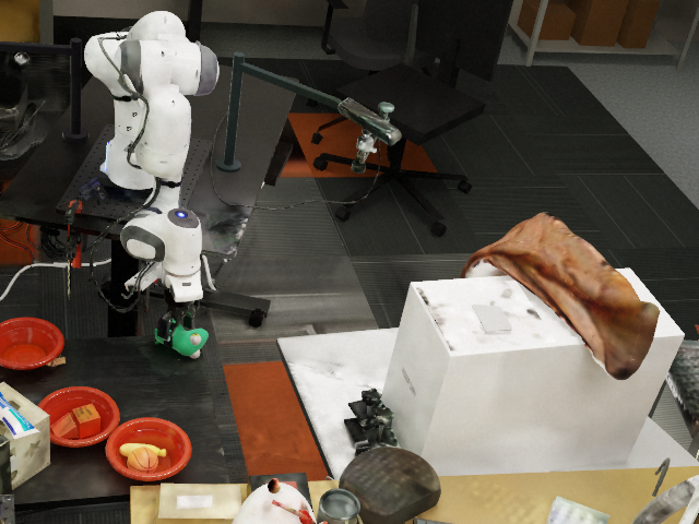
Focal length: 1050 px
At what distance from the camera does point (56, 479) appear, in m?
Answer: 2.14
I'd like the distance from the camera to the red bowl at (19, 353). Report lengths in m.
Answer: 2.42
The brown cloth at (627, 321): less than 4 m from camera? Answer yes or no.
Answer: Yes.
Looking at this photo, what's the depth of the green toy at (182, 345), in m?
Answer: 2.46
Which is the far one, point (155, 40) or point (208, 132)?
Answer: point (208, 132)
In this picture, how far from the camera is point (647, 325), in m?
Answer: 2.15
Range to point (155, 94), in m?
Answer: 2.14
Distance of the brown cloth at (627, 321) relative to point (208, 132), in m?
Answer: 1.38
